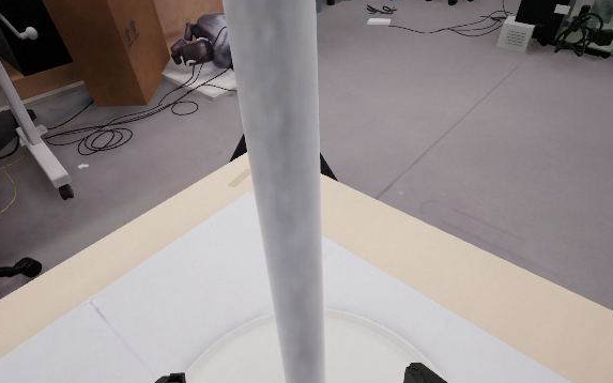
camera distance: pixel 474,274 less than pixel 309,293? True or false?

false

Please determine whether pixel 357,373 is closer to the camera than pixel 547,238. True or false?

true

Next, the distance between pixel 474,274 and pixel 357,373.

173 mm

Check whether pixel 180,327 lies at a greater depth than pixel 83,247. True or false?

false

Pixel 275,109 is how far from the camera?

84 mm

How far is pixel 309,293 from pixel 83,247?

1384 mm

